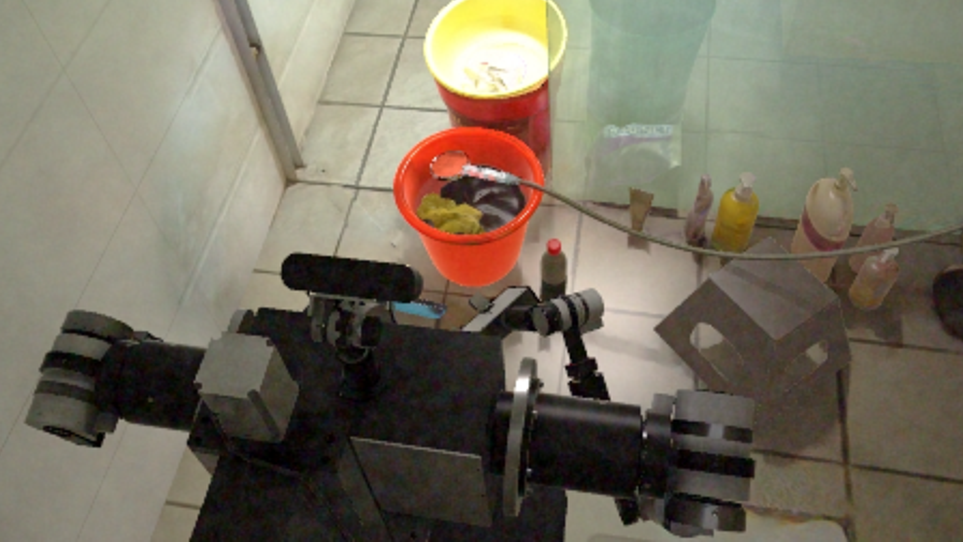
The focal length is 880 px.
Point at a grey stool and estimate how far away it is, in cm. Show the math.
Position in the image: (736, 304)
Edges: (707, 385), (820, 280)
Apparent size = sqrt((820 - 707)**2 + (385 - 280)**2) = 154 px
Physical size ~ 33.2 cm
Distance = focal length * physical size / apparent size = 880 * 33.2 / 154 = 189.7 cm
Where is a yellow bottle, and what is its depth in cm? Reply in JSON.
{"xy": [746, 203], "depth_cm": 199.9}
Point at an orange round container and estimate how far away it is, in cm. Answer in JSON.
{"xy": [497, 147], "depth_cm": 206.0}
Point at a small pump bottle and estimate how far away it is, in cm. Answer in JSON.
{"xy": [882, 274], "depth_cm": 190.2}
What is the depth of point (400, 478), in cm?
113.0
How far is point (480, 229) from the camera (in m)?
1.98
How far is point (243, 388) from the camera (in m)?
0.69
